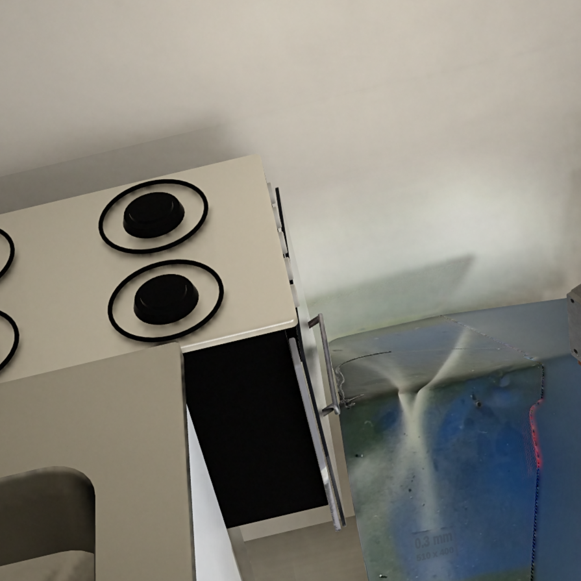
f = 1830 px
Say whether the surface at (534, 358) is located less than 1 m from the camera that shot this. Reply YES or NO. -> NO
how far away is the surface at (376, 52) from the camera in this shot
Answer in m. -> around 2.42 m
What's the distance from my viewpoint to the surface at (478, 415)? Answer in m. -> around 2.40 m
Please tell me the depth of the surface at (572, 493) as seen from the camera. Answer in m. -> around 2.36 m
How far away does the surface at (42, 144) sit from the point where this was shot? Answer in m. -> around 2.44 m
In this picture, how far from the camera is the surface at (402, 356)? Answer in m. -> around 2.57 m
At what distance from the camera does the surface at (190, 354) appear? Answer in m. -> around 2.18 m
